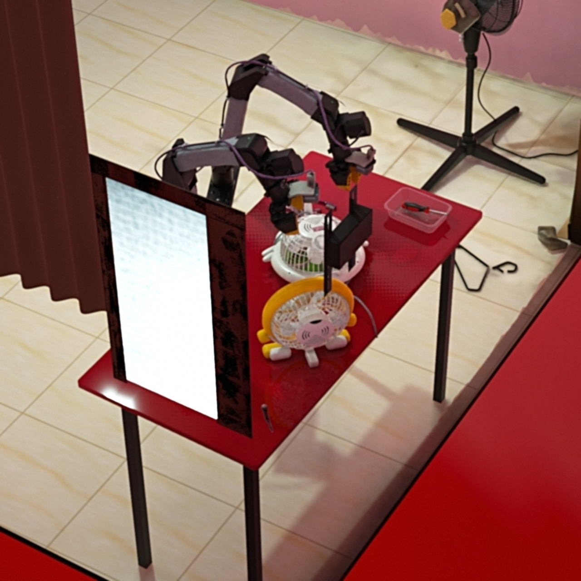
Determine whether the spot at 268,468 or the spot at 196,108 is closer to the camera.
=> the spot at 268,468
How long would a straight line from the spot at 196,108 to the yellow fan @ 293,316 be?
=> 234 cm
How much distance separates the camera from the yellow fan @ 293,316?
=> 435 cm
